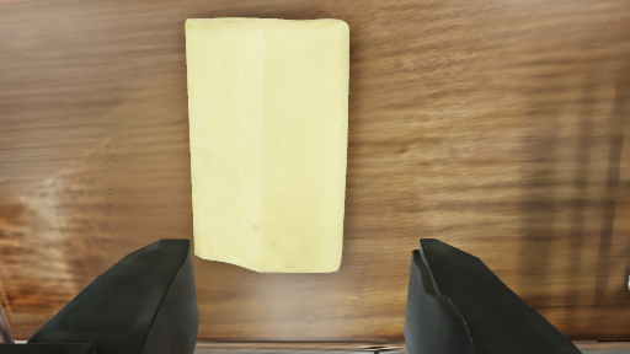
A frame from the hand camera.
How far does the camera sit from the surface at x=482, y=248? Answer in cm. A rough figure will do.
20 cm
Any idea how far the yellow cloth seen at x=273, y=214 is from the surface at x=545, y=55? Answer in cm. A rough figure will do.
12 cm
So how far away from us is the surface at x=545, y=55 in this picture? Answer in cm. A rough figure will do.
17 cm
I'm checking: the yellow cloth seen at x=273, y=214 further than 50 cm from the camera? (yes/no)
no
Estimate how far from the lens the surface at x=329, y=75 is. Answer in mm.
169 mm
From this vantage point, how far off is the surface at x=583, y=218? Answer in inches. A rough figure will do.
7 in
